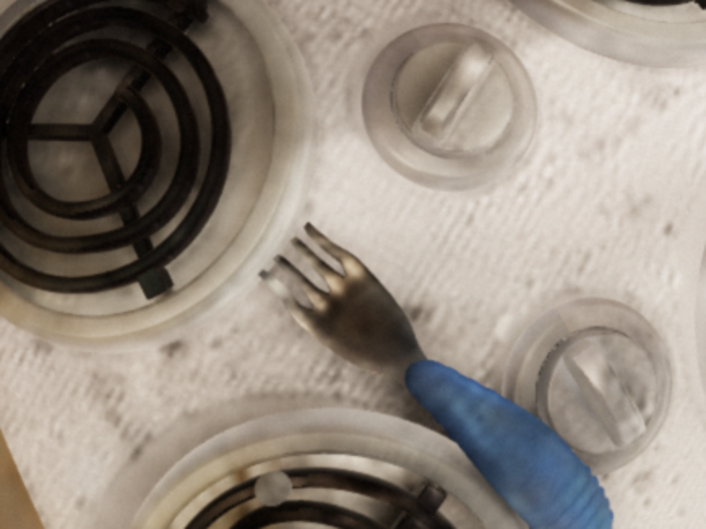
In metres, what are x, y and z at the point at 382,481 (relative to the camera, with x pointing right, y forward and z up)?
(0.008, 0.167, -0.059)

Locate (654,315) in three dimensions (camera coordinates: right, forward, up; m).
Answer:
(0.093, 0.182, -0.016)

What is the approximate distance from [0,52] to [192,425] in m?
0.137

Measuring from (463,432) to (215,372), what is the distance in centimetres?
7.5

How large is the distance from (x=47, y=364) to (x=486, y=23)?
17.9 cm

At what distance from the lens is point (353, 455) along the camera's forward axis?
17.2 cm

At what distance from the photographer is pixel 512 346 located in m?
0.183

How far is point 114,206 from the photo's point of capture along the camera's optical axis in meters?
0.175

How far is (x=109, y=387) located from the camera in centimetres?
18.7

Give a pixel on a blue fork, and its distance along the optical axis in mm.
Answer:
(372,339), 182 mm

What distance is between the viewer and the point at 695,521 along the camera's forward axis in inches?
6.91

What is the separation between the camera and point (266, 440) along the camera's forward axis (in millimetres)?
173

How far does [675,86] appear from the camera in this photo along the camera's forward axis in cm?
18.8

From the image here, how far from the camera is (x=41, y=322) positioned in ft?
0.582

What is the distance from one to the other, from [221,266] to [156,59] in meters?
0.065
